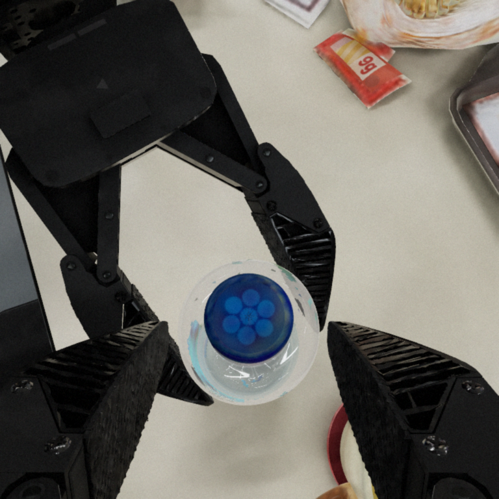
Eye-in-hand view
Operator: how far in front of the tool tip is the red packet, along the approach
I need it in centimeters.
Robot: 31.3 centimeters
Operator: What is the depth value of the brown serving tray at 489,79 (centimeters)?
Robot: 40.6 centimeters
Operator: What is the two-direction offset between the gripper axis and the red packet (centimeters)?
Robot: right: 11.0 centimeters / up: 12.6 centimeters
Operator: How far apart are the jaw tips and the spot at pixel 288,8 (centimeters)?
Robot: 40.1 centimeters
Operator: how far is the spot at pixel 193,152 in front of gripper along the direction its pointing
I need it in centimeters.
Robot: 4.9 centimeters
